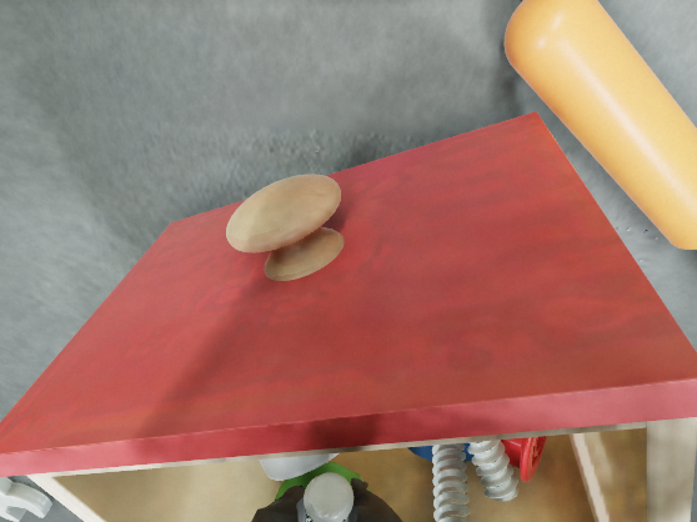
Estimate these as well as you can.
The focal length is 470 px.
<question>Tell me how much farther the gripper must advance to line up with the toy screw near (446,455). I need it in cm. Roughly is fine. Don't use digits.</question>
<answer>Three centimetres</answer>
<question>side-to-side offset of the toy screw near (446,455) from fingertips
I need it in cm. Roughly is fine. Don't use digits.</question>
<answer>Four centimetres to the right</answer>
